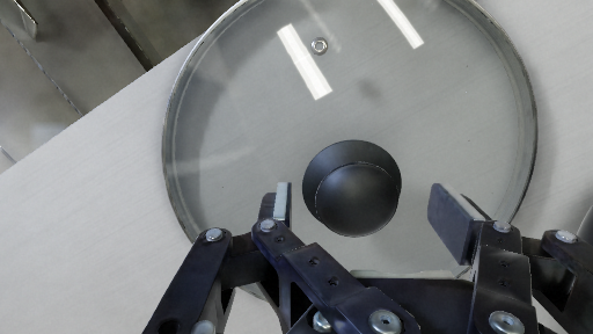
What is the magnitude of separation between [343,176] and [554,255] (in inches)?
3.58

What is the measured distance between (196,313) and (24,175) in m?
0.231

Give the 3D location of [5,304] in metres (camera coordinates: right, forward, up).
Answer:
(-0.249, 0.275, -0.117)

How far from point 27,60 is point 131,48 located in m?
0.516

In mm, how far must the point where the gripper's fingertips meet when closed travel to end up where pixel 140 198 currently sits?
163

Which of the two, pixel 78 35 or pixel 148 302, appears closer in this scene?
pixel 148 302

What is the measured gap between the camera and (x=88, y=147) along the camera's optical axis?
0.735ft

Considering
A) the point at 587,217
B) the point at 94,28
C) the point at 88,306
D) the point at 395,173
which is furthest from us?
the point at 94,28

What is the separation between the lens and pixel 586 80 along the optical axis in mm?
205

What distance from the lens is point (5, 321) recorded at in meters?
0.282

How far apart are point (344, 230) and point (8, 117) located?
0.593 metres

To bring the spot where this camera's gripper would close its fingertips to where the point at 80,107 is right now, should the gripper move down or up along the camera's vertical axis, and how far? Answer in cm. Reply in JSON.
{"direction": "up", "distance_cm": 13.6}

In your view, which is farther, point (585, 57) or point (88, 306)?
point (88, 306)

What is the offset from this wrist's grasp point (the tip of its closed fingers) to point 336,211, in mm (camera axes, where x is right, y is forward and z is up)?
(-11, 4, -10)

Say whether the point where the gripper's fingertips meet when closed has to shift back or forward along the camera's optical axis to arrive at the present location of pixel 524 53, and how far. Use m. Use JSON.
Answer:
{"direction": "forward", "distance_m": 0.030}

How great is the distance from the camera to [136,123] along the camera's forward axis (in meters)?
0.218

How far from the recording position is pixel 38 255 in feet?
0.843

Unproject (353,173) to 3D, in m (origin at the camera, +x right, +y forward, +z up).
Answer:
(0.030, 0.169, -0.003)

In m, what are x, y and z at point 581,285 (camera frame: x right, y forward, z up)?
(0.087, 0.098, -0.036)

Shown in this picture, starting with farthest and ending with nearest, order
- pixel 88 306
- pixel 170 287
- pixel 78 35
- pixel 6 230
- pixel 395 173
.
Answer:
pixel 78 35
pixel 88 306
pixel 6 230
pixel 395 173
pixel 170 287

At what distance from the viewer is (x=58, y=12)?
75.4cm

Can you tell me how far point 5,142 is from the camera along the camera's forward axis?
0.483m

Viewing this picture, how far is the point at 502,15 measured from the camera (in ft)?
0.630

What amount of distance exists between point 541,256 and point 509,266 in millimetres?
31

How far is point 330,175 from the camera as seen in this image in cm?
17.3

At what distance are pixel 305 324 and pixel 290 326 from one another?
0.024 metres

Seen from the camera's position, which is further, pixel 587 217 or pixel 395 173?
pixel 587 217
